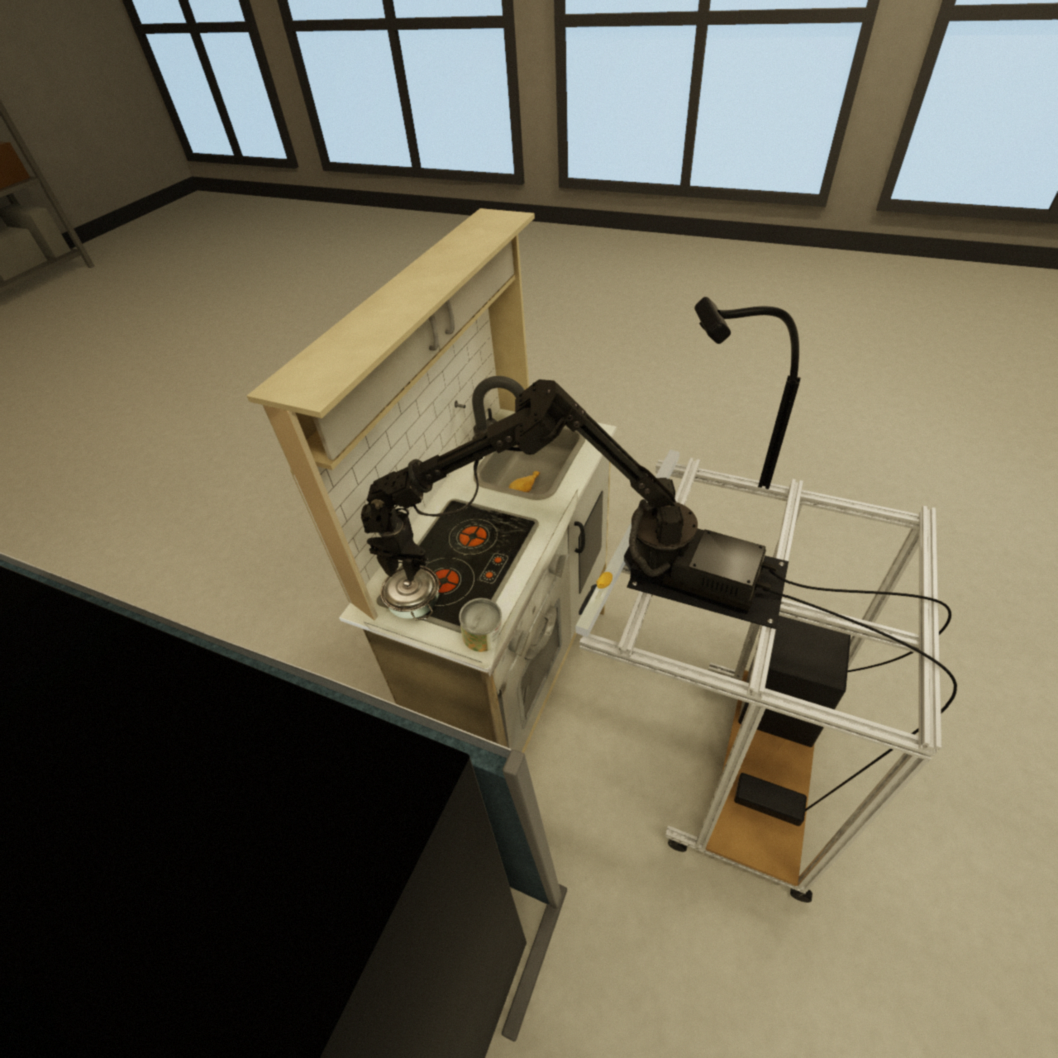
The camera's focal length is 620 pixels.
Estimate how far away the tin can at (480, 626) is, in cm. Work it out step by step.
Physical span ≈ 8.4 cm
Endpoints: (480, 598), (480, 652)
Span in the image = 652 - 598 = 54 px
Distance from the camera = focal length · physical span / span in the image = 620 · 8.4 / 54 = 96.4 cm
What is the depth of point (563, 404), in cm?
77.4
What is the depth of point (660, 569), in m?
0.926
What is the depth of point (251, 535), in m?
2.182
